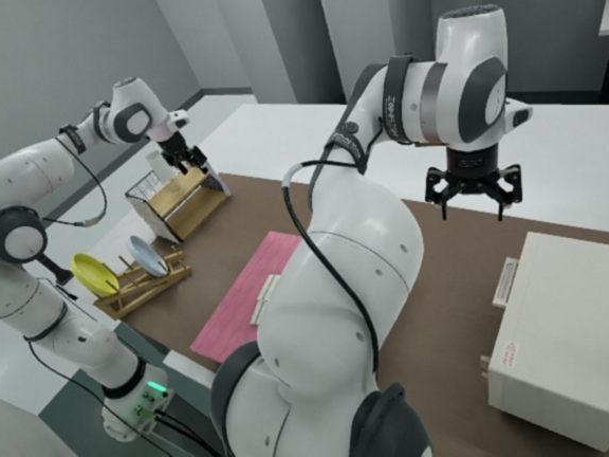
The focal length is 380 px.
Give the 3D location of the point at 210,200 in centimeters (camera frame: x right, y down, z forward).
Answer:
(-41.4, -12.4, 168.6)

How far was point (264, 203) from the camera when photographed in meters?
1.58

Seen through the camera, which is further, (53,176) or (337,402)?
(53,176)

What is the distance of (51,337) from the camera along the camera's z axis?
0.97 m

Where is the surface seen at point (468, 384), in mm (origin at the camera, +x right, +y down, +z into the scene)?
(377, 357, 857)

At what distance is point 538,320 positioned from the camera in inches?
28.04

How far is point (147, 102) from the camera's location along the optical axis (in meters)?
1.05

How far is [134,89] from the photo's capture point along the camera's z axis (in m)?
1.02

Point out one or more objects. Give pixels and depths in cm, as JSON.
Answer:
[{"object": "light blue plate", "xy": [143, 249], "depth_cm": 142.8}, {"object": "tall glass", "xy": [158, 162], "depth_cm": 147.1}, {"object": "yellow plate", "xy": [90, 270], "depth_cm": 133.2}, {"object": "white toaster oven", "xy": [587, 313], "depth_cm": 69.2}, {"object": "wooden dish rack", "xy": [178, 276], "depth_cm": 139.9}]

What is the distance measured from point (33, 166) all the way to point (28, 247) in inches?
7.03

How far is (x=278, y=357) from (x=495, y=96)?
37.3cm

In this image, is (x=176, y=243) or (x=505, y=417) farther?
(x=176, y=243)

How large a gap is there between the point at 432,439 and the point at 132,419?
33.81 inches

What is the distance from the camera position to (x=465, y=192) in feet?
2.06

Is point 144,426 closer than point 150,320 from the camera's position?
Yes

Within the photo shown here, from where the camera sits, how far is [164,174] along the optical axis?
1.50 m

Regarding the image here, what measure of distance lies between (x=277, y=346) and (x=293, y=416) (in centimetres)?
7.3

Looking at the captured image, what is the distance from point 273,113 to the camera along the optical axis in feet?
7.03
